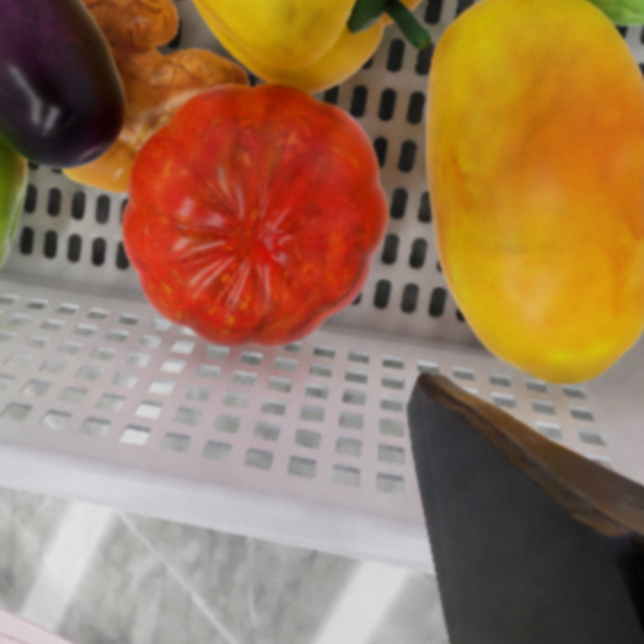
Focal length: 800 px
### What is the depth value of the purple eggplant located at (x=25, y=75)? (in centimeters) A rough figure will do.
The camera is 21 cm from the purple eggplant located at (x=25, y=75).

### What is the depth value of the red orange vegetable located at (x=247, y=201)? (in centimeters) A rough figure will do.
The camera is 22 cm from the red orange vegetable located at (x=247, y=201).

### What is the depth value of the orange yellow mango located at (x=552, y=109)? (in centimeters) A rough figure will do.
The camera is 23 cm from the orange yellow mango located at (x=552, y=109).

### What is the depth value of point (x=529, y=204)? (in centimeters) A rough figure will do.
The camera is 23 cm from point (x=529, y=204).

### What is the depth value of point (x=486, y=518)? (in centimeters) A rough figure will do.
The camera is 12 cm from point (x=486, y=518).

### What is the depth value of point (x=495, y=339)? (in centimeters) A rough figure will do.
The camera is 25 cm from point (x=495, y=339).

